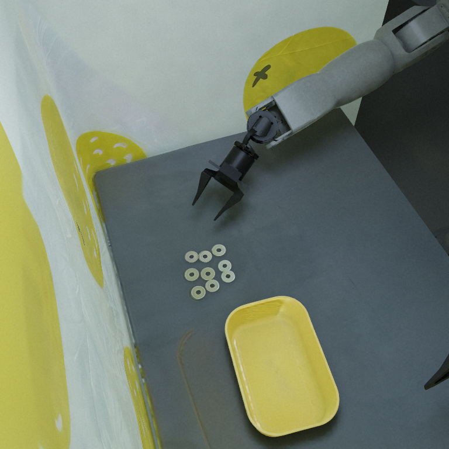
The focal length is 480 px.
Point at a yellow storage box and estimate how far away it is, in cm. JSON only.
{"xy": [285, 390], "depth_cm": 90.8}
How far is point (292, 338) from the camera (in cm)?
96.7
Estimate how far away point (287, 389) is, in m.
0.908
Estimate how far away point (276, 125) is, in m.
0.991
